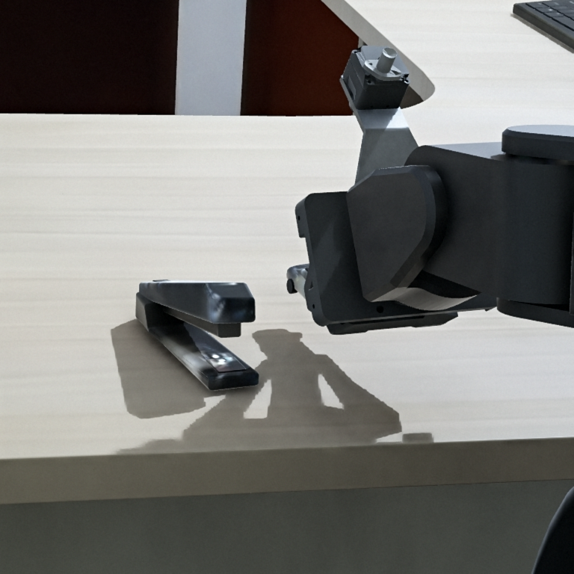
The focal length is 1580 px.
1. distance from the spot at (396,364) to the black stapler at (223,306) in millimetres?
115
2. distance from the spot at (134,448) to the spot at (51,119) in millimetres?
572
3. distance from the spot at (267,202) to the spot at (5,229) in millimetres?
190
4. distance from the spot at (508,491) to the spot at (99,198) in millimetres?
354
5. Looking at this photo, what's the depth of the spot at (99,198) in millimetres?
1102
